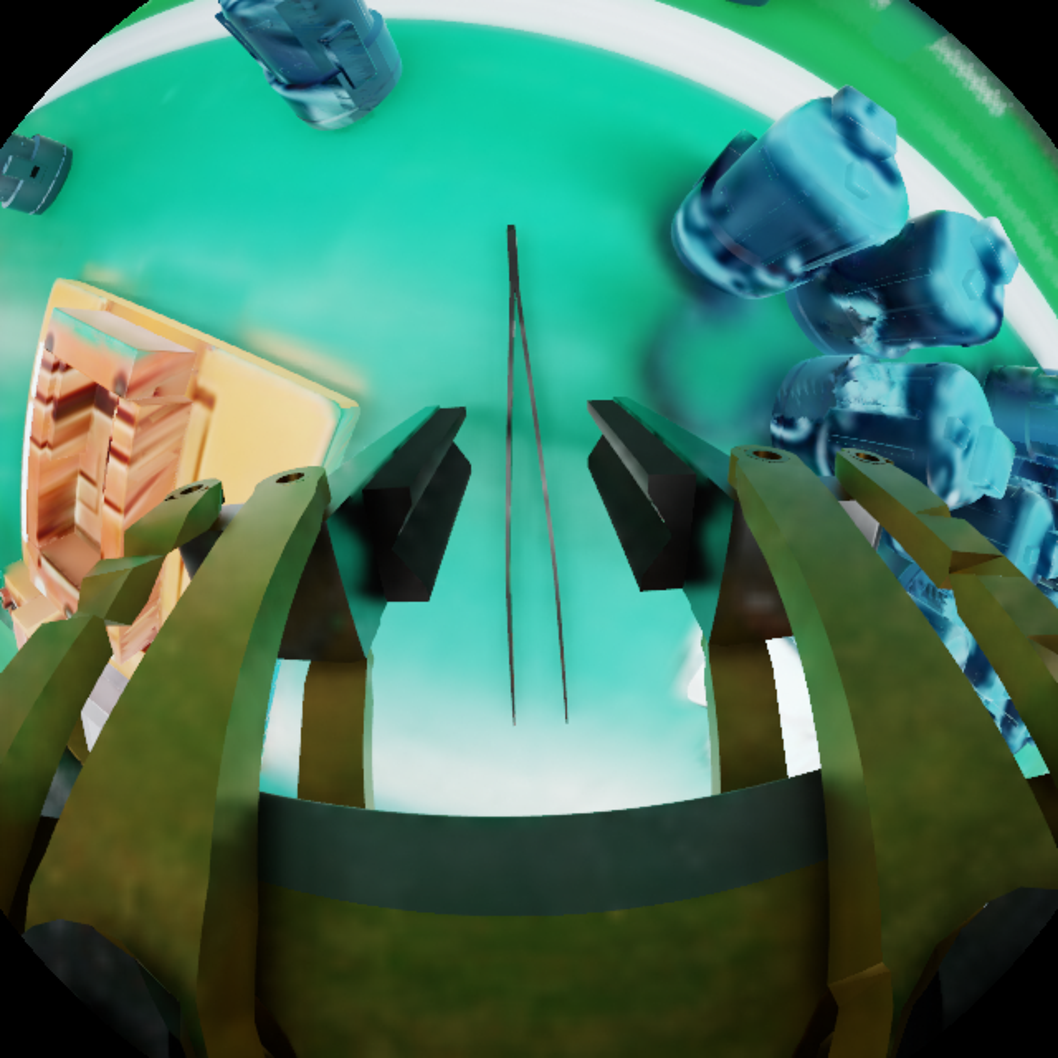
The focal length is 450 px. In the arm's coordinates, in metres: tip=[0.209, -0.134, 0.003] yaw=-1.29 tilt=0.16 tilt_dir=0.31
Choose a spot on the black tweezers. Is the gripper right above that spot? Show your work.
Black tweezers: at (513, 276)
Going straight down, the gripper lands at: (528, 433)
Error right in the image ≈ -0.001 m
Error up in the image ≈ 0.049 m
Image right, in the arm's axes = (cos(yaw), sin(yaw)) = (cos(-1.29), sin(-1.29)) = (0.277, -0.961)
Image up, in the arm's axes = (-sin(yaw), cos(yaw)) = (0.961, 0.277)
Move = error right · image right + error up · image up = -0.001 · (0.277, -0.961) + 0.049 · (0.961, 0.277) = (0.047, 0.015) m
Target = tip + move = (0.209, -0.134) + (0.047, 0.015) = (0.256, -0.119) m
Length of the move = √(0.047² + 0.015²) = 0.049 m
Lined up (within 0.02 m)? 0.049 ≥ 0.02, so no
